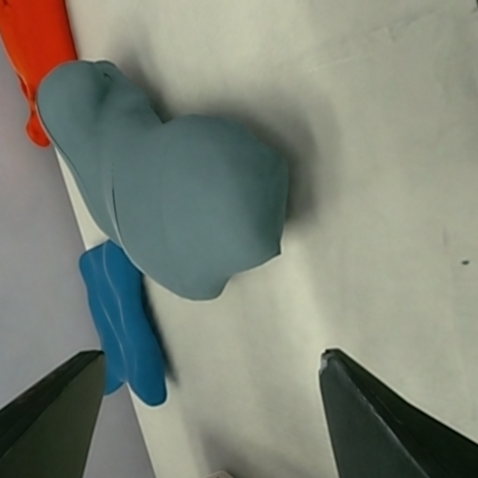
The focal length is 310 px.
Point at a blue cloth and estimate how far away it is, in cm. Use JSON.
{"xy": [115, 314], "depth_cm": 51.6}
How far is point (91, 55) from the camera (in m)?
0.43
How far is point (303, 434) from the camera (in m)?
0.28
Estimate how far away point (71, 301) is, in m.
0.68
